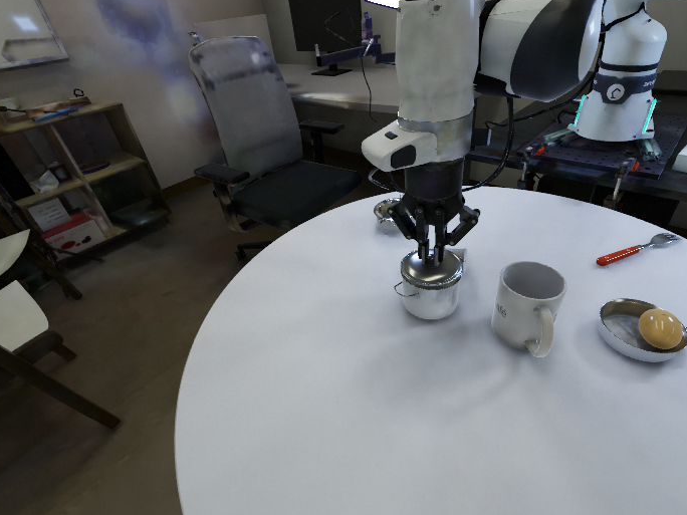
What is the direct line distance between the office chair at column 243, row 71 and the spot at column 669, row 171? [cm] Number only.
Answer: 144.4
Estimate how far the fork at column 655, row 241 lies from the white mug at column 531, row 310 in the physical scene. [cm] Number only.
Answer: 39.1
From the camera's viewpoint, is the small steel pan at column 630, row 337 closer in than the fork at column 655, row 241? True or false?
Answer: True
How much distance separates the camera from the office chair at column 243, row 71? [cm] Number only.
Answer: 145.4
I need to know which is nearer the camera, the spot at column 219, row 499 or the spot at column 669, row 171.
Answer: spot at column 219, row 499
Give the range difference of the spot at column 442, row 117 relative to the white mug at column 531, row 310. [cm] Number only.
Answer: -7.2
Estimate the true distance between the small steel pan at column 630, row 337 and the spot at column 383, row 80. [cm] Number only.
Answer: 191.4
